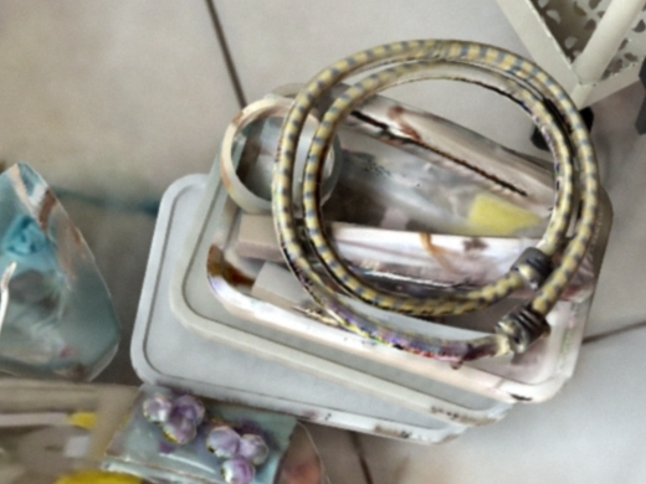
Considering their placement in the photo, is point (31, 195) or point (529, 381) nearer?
point (529, 381)

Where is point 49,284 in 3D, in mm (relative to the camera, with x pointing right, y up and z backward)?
(-137, -21, -1059)

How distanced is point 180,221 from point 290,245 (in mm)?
158

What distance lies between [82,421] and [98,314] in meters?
0.055

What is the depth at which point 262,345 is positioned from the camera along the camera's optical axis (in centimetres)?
104.3

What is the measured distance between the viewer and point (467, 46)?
3.289ft

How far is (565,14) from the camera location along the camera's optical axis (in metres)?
1.199

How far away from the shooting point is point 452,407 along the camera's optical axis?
3.426 ft

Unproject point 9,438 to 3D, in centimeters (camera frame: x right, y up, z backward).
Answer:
(-15.8, -9.9, -106.7)

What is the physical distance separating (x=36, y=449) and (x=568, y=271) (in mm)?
282

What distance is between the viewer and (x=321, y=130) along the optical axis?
992 millimetres

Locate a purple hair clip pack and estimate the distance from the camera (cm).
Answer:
(218, 427), 106.0 cm

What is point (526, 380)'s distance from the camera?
1.002m

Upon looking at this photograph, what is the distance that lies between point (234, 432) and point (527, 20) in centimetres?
29.1

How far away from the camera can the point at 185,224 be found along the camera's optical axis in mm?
1116

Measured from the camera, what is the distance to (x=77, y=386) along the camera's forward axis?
1.077 meters
